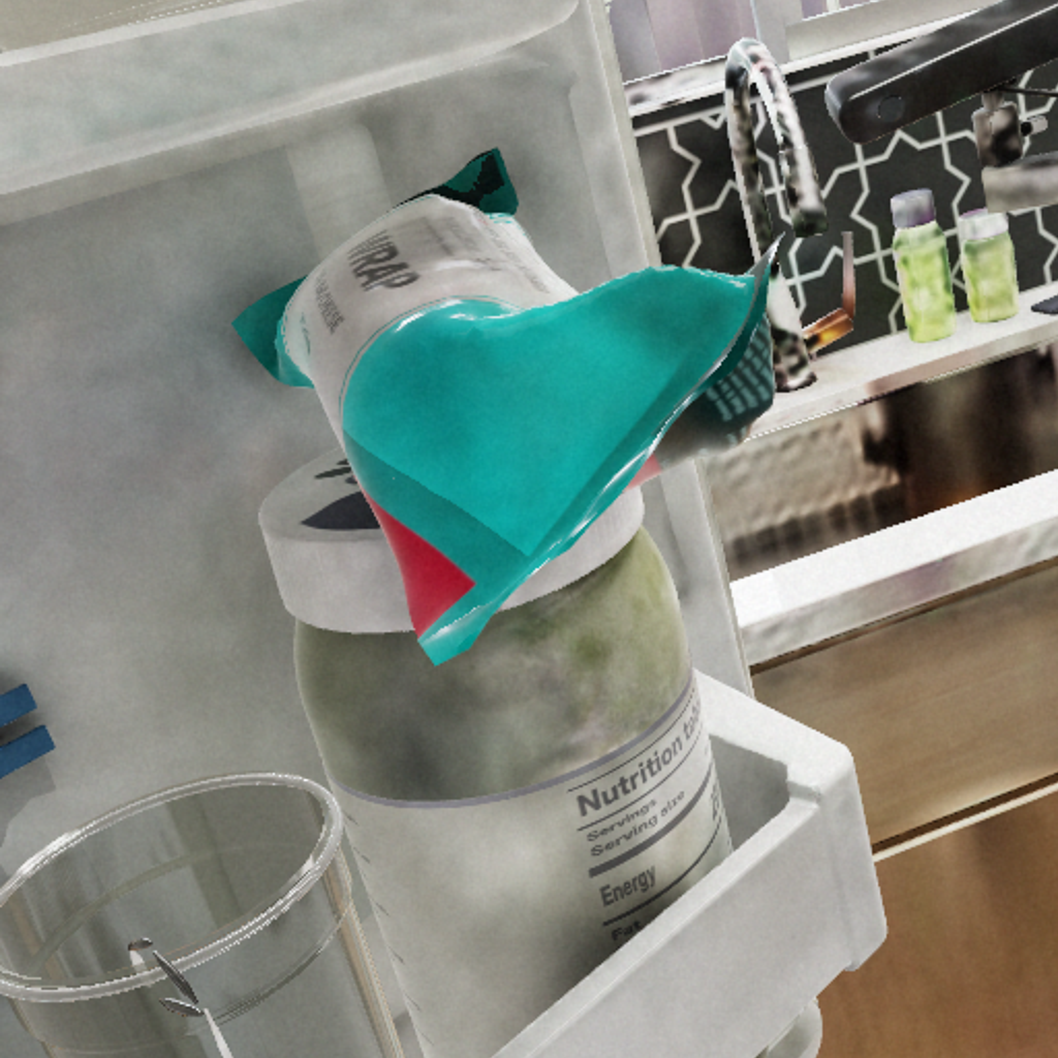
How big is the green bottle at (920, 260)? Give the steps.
Physical size ~ 17.3 cm
Edges: (911, 190), (932, 340)
Size in pixels = sqrt((932 - 911)**2 + (340 - 190)**2) = 151 px
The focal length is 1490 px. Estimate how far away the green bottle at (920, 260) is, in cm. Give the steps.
Distance = focal length * physical size / size in pixels = 1490 * 17.3 / 151 = 170.7 cm
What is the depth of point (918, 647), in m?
1.234
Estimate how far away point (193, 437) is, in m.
0.340
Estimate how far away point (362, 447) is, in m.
0.231
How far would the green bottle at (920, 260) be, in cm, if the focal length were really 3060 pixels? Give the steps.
Distance = focal length * physical size / size in pixels = 3060 * 17.3 / 151 = 350.6 cm
